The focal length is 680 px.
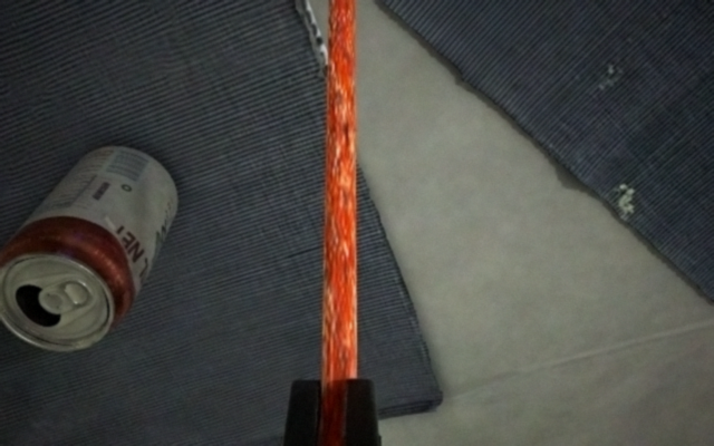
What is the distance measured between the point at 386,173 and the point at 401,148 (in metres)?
0.018

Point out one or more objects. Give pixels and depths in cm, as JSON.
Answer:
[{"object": "orange straw", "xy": [337, 231], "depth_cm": 17.9}]

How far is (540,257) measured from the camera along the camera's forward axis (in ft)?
1.485

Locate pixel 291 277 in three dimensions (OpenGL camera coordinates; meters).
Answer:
(-0.044, -0.036, -0.453)

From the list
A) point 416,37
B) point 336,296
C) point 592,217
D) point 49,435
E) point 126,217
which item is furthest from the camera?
point 49,435

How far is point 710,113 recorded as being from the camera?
0.404 metres

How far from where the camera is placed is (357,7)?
0.374m

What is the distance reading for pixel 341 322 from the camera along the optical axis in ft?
0.550

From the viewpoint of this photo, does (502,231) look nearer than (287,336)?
Yes

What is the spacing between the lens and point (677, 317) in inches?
18.84

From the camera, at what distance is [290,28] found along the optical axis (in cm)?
37.6

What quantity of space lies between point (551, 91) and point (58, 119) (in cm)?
28.9

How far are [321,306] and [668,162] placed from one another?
241 millimetres

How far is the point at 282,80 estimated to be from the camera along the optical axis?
390 mm

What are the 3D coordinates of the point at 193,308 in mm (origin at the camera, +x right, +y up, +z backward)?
(-112, -58, -464)

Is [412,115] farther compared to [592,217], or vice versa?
[592,217]

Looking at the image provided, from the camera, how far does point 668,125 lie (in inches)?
16.04

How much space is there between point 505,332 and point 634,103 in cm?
18.0
